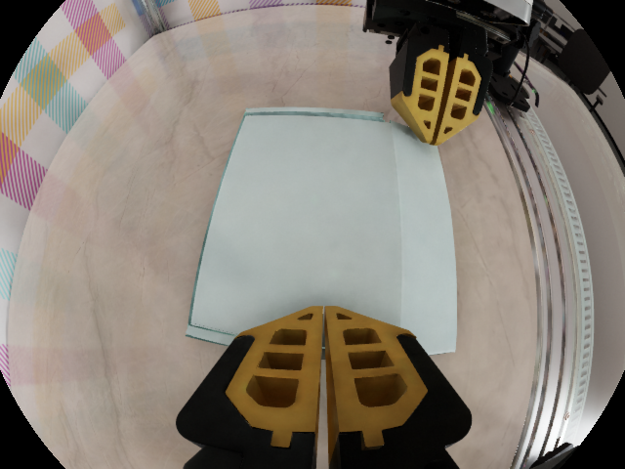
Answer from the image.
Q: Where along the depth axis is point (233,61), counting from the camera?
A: Around 10 inches.
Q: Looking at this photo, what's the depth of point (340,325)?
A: Roughly 3 inches.
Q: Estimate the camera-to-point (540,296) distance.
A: Maybe 5 inches.
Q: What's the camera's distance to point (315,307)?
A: Close to 3 inches.
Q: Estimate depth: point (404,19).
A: Close to 3 inches.
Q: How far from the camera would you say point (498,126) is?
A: Depth: 8 inches.
